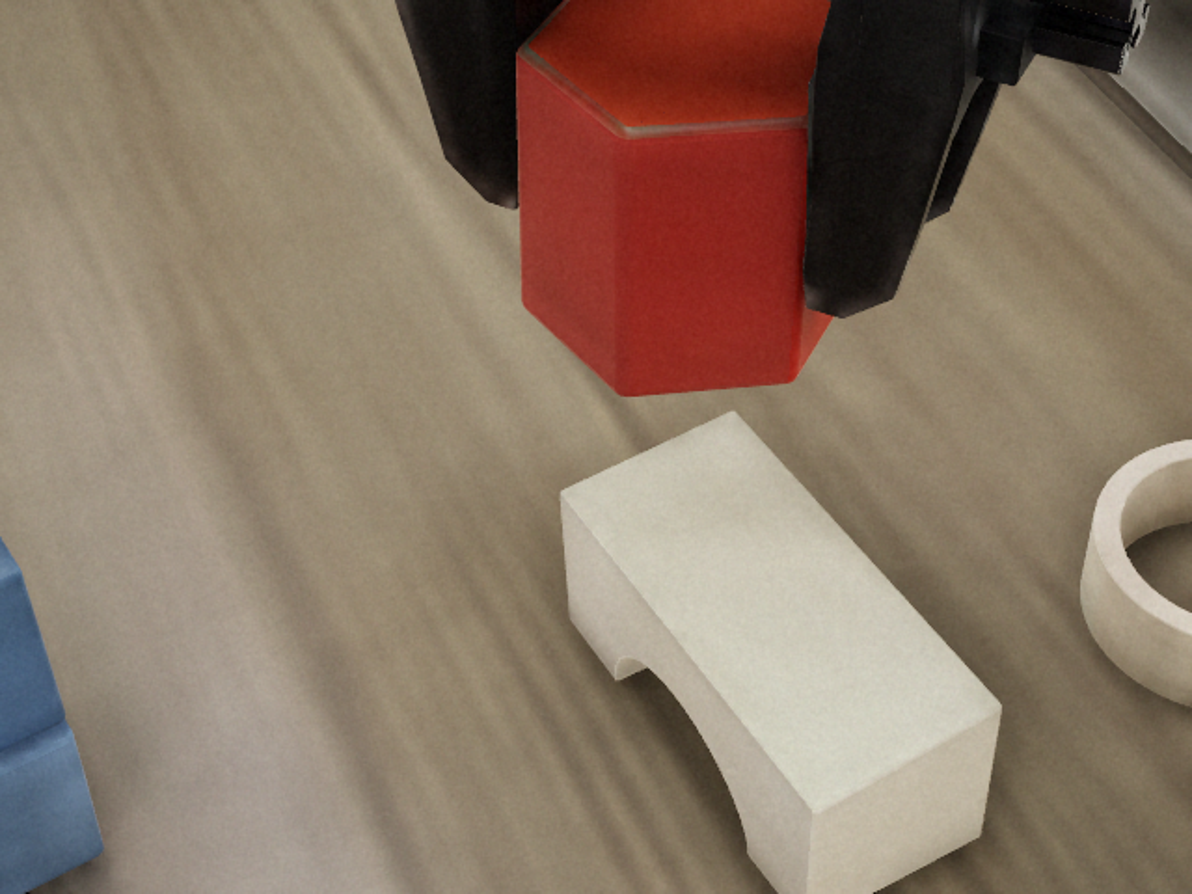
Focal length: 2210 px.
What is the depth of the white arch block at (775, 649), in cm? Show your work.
True size ≈ 6.7 cm
Edges: (631, 458), (935, 860)
Size in pixels = √((935 - 631)² + (860 - 458)²) = 504 px
Distance from the camera = focal length · true size / size in pixels = 2210 · 6.7 / 504 = 29.4 cm
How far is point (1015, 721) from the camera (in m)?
0.304
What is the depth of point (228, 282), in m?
0.374
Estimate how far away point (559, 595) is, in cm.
32.2
